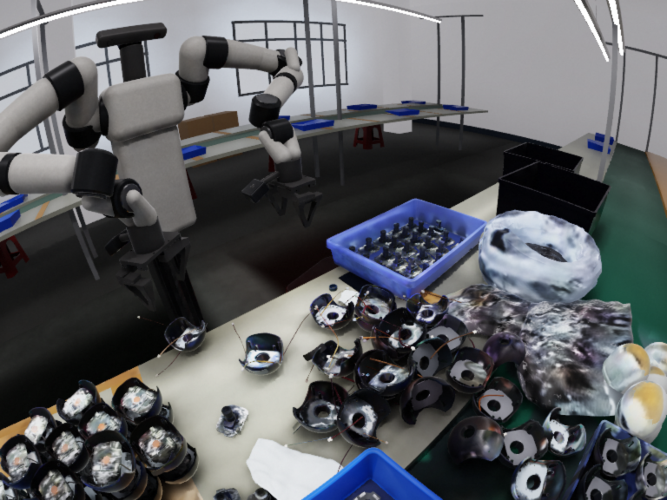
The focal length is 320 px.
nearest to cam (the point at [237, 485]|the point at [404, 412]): the point at [237, 485]
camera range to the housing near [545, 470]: 31.2 centimetres
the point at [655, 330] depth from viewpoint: 50.3 centimetres
